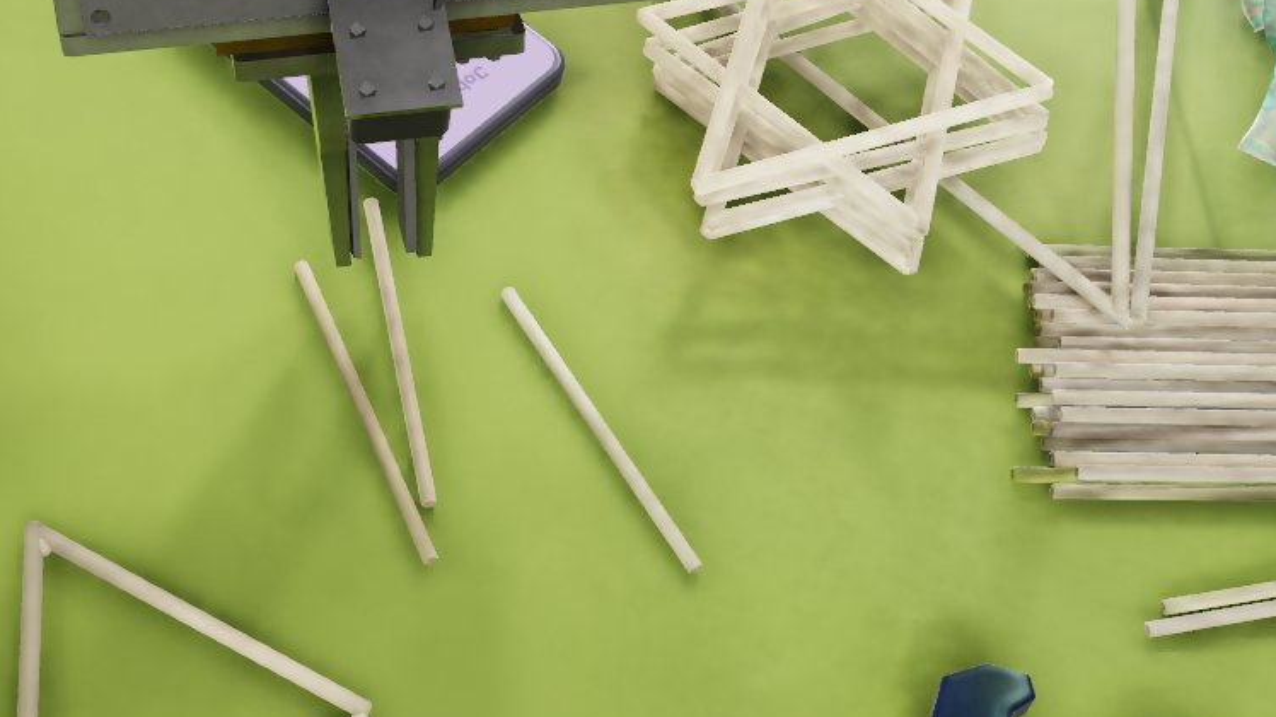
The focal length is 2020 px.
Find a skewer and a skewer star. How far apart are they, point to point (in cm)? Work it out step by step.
Skewer: at (1063, 415), depth ≈ 56.2 cm
Skewer star: at (768, 137), depth ≈ 58.9 cm
Difference across the image ≈ 11.2 cm
Depth difference = 58.9 − 56.2 = 2.7 cm
Distance = √(difference across the image² + depth difference²) = √(11.2² + 2.7²) = 11.5 cm
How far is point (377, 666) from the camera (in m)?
0.513
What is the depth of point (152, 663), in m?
0.506
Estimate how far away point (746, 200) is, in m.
0.606
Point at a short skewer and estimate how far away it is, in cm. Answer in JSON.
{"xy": [374, 212], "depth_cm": 58.5}
